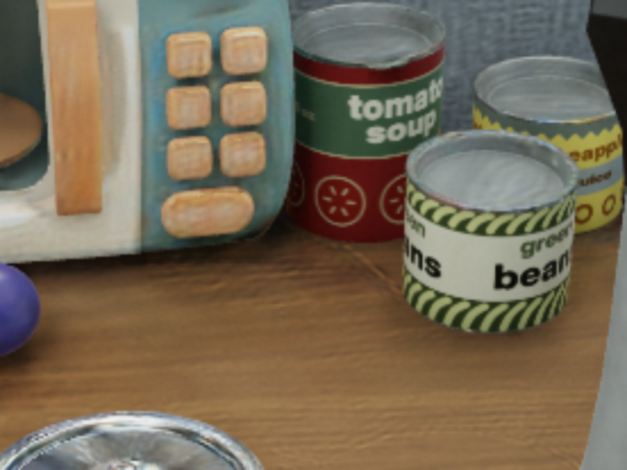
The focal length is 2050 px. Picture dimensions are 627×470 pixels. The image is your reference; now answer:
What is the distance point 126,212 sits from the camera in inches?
32.67

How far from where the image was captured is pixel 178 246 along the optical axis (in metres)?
0.84

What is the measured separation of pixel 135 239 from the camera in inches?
32.93

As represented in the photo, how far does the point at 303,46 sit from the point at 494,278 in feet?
0.46

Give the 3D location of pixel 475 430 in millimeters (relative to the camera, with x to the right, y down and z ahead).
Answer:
(59, 71, 744)

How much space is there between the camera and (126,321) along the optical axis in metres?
0.81

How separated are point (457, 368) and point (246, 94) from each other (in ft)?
0.45

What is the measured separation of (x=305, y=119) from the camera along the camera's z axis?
85.2 cm

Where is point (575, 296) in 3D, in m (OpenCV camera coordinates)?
(0.106, 0.025, 0.831)

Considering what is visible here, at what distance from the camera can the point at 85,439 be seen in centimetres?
73.3

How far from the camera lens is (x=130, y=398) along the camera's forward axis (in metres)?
0.76

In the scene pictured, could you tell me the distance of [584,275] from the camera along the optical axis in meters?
0.85

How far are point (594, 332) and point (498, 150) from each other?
0.279 ft

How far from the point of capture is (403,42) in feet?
2.84

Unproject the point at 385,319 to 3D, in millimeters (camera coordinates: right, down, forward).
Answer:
(28, 33, 813)
